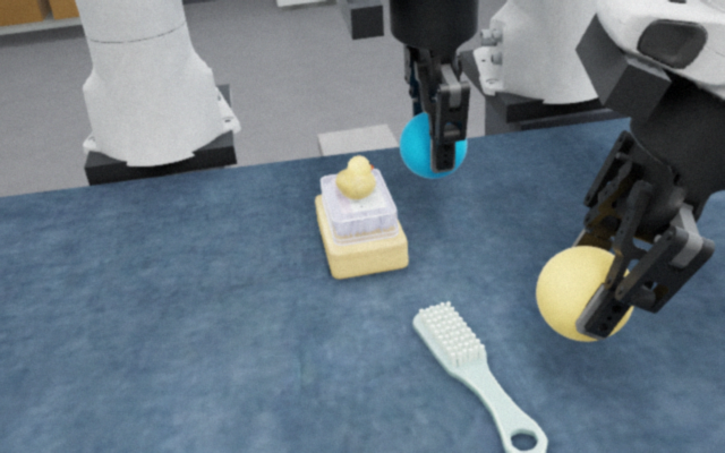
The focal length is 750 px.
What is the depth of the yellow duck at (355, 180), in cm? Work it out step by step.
True size ~ 3.7 cm
Opposite edges: (342, 194), (371, 165)
Size in the image = sqrt((371 - 342)**2 + (194 - 165)**2) = 41 px
Depth = focal length * true size / size in the image = 750 * 3.7 / 41 = 67.7 cm
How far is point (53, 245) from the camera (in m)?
0.760
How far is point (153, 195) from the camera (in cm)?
83.2
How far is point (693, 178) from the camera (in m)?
0.420
